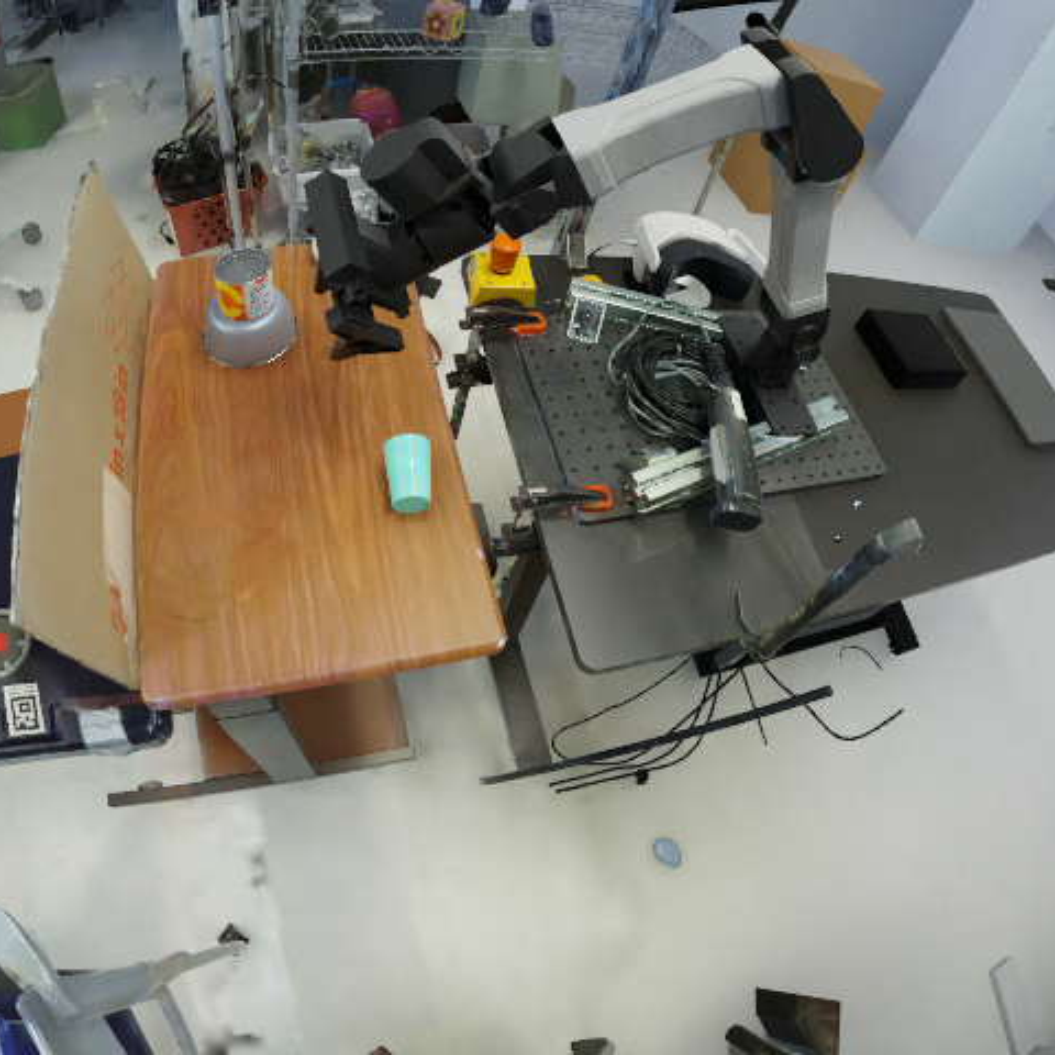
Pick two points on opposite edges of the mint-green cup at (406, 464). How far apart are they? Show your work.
Actual size ≈ 7.8 cm
Endpoints: (406, 433), (406, 512)
Size in the image = 512 - 433 = 79 px
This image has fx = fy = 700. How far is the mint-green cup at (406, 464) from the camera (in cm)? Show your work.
Distance from the camera = focal length · actual size / size in the image = 700 · 7.8 / 79 = 69.1 cm
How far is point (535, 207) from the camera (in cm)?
49.8
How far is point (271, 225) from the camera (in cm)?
194.6
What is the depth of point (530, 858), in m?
1.239
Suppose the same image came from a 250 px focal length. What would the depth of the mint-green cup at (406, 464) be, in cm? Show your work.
Distance from the camera = focal length · actual size / size in the image = 250 · 7.8 / 79 = 24.7 cm
